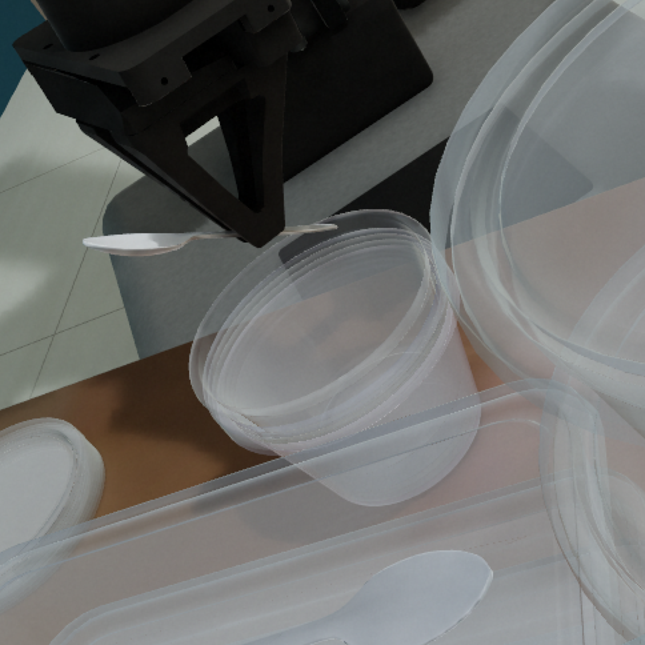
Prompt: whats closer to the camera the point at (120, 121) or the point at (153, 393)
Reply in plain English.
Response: That would be the point at (120, 121).

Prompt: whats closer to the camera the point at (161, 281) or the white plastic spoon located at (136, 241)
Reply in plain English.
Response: That would be the white plastic spoon located at (136, 241).

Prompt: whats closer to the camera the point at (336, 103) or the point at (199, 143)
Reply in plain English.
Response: That would be the point at (336, 103).

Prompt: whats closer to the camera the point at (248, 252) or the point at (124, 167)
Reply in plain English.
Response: That would be the point at (248, 252).

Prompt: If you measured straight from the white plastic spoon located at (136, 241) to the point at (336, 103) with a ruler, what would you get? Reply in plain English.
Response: Roughly 50 centimeters.

